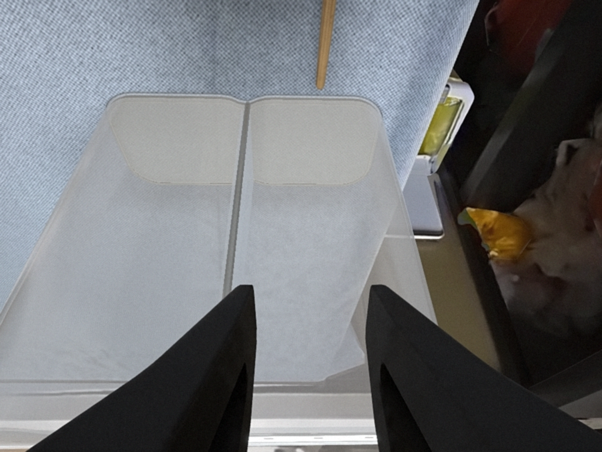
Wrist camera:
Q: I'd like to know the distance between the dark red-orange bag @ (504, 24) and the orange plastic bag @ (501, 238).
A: 45.4 cm.
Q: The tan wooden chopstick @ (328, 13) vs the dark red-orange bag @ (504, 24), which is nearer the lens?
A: The tan wooden chopstick.
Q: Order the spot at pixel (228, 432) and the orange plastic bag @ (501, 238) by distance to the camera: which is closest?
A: The spot at pixel (228, 432).
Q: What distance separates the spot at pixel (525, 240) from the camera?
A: 68.8 cm.
